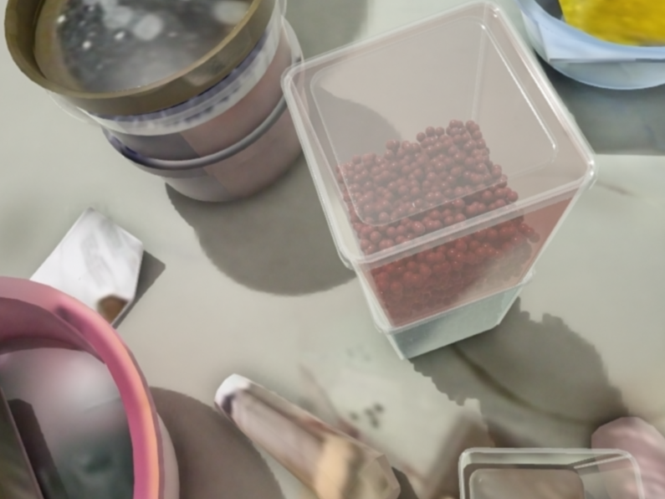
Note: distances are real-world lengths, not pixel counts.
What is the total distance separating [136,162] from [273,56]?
0.250 ft

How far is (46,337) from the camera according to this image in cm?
21.2

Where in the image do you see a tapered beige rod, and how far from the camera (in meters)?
(363,470), 0.184 meters

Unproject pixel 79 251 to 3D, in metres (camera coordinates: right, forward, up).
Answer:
(-0.122, 0.260, -0.001)

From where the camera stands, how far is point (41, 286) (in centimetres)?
19.0

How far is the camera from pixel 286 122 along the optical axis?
9.27 inches

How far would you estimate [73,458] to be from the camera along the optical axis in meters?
0.19

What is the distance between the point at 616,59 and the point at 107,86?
7.68 inches

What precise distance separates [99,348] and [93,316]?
1.2cm

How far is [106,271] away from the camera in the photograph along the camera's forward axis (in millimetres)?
254

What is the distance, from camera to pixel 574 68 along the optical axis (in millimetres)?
239

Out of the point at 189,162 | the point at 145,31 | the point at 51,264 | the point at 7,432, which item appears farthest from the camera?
the point at 51,264

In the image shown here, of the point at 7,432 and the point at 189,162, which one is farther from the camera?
the point at 189,162

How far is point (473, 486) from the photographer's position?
184 millimetres

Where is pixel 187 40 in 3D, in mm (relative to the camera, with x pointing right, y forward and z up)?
(-52, 195, 76)

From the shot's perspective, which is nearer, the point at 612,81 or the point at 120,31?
the point at 120,31

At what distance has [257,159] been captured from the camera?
24.2 cm

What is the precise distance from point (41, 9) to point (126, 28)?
45 millimetres
